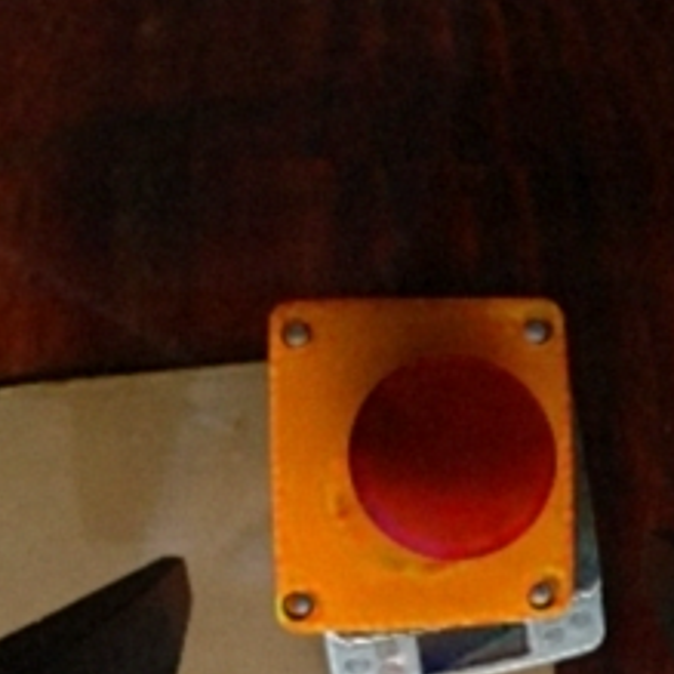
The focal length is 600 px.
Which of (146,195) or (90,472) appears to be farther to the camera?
(146,195)

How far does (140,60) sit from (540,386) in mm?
245

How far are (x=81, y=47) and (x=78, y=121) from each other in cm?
4.8

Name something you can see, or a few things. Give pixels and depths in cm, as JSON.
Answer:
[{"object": "emergency stop button", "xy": [469, 426], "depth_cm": 10.1}]

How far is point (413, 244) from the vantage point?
0.803ft

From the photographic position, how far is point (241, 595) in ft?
0.70

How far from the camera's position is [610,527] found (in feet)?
0.72

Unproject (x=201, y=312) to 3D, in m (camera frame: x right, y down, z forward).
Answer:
(-0.055, -0.011, 0.241)

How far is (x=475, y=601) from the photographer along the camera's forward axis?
12.8 cm

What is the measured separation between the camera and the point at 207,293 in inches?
9.54

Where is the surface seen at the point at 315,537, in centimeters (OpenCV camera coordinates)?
(-0.5, 4.5, 13.2)

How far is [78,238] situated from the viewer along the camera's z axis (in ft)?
0.82

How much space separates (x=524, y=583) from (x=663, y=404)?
14.2 cm

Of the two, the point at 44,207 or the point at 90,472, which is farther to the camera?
the point at 44,207

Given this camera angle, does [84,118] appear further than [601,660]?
Yes

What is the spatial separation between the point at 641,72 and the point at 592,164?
0.233ft

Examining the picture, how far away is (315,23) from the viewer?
270 millimetres

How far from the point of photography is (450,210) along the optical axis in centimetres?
24.8
